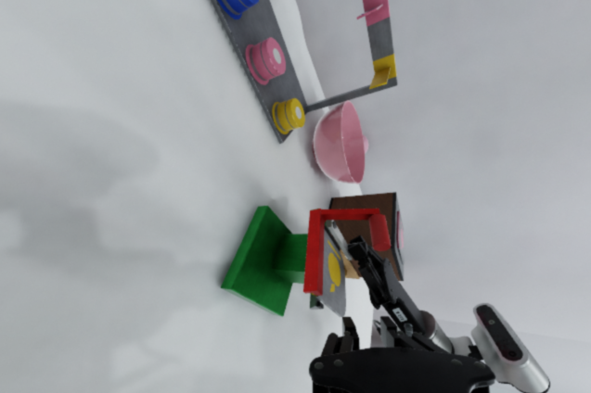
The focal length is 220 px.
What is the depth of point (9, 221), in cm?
10.8
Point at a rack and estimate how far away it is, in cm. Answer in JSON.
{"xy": [377, 17], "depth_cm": 27.4}
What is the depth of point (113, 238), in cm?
14.4
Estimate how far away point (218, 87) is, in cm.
22.7
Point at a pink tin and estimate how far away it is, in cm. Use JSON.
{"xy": [274, 63], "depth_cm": 25.6}
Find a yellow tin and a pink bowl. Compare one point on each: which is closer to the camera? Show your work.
Yellow tin: at (289, 110), depth: about 28.6 cm
Pink bowl: at (340, 150), depth: about 34.6 cm
Depths: 28.6 < 34.6
Closer to the camera: yellow tin
